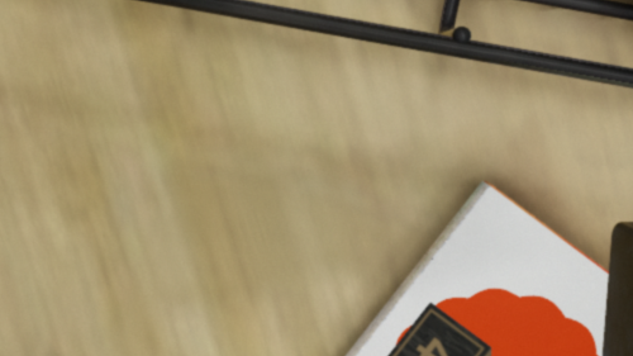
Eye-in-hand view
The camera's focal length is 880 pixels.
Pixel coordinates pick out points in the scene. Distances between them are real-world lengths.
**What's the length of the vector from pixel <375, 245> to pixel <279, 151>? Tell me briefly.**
Somewhere around 3.6 cm.

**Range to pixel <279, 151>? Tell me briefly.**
Maybe 23.6 cm.

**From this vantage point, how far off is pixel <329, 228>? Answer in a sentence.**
Its depth is about 23.7 cm.

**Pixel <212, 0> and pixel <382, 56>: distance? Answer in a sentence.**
My estimate is 6.5 cm.

